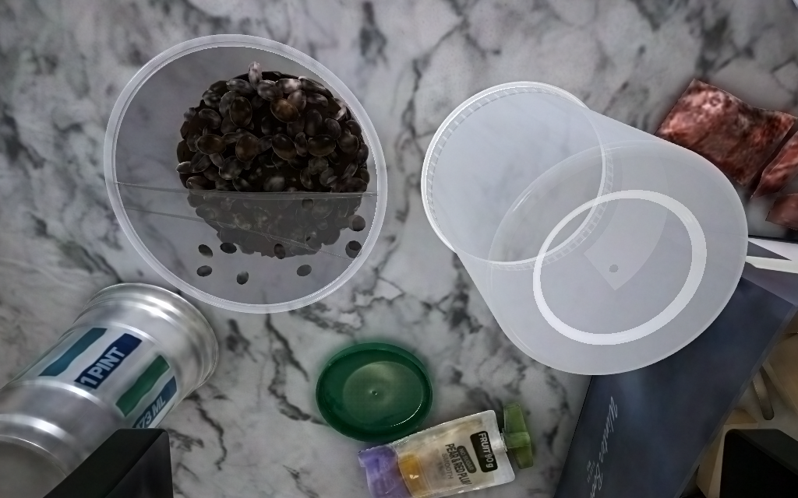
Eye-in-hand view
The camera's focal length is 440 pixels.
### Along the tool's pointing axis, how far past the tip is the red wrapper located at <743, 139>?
About 186 mm.

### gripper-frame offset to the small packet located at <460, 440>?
Right 38 mm, down 139 mm, forward 228 mm.

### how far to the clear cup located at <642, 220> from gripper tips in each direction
Right 71 mm, up 36 mm, forward 66 mm.

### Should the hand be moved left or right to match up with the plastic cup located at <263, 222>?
Left.

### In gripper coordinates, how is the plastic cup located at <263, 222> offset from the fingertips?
Left 58 mm, up 34 mm, forward 84 mm.

